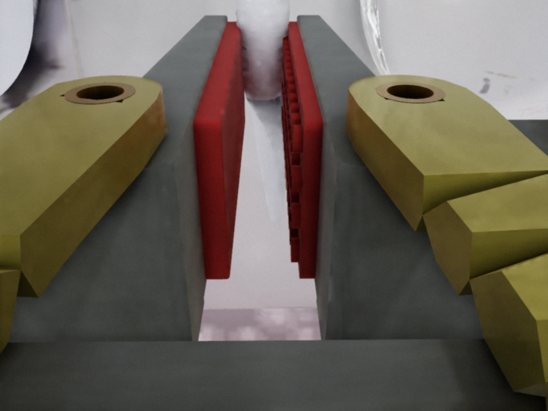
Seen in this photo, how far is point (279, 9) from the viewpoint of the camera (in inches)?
3.71

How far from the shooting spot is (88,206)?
0.033 meters

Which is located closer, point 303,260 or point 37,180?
point 37,180

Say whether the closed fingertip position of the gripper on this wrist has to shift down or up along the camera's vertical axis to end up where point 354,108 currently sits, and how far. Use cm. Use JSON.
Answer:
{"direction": "down", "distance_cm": 1.8}

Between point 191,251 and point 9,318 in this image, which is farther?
point 191,251

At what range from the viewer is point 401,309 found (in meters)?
0.051

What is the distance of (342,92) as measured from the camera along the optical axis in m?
0.060

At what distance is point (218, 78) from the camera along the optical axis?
0.225ft

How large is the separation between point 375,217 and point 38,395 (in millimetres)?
30

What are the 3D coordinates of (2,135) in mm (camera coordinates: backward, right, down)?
(-37, -19, -5)

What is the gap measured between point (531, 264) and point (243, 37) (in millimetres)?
82

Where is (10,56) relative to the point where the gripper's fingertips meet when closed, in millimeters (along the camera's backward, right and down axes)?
(-163, -134, -51)

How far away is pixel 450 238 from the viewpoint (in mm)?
28

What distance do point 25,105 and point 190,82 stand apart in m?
0.025

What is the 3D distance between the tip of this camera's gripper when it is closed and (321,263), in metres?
0.059

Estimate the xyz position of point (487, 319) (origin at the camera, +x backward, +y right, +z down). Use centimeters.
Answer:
(-2.5, 1.0, 0.5)

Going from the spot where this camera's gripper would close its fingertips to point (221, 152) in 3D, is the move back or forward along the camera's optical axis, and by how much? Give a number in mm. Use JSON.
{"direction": "back", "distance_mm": 50}

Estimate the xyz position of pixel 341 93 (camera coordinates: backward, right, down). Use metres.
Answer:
(-0.060, 0.008, -0.013)

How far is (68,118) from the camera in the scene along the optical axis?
40 mm

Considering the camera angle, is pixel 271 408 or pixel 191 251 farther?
pixel 191 251

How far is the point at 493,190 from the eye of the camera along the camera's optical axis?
30mm

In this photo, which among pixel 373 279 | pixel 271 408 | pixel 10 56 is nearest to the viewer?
pixel 271 408

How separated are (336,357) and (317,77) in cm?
4.7

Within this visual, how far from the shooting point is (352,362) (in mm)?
25

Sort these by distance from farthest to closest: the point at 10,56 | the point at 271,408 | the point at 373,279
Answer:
the point at 10,56
the point at 373,279
the point at 271,408

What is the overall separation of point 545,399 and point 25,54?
0.971 ft
